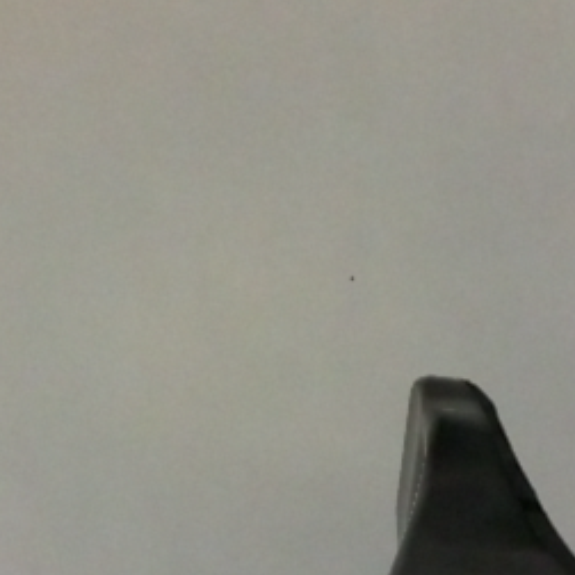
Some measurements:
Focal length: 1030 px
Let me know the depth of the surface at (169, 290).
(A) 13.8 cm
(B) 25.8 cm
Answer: B
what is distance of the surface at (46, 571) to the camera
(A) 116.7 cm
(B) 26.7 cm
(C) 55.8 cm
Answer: B
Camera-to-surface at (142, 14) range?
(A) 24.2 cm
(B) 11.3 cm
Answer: A
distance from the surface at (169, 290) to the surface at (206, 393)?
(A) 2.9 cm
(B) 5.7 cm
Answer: A
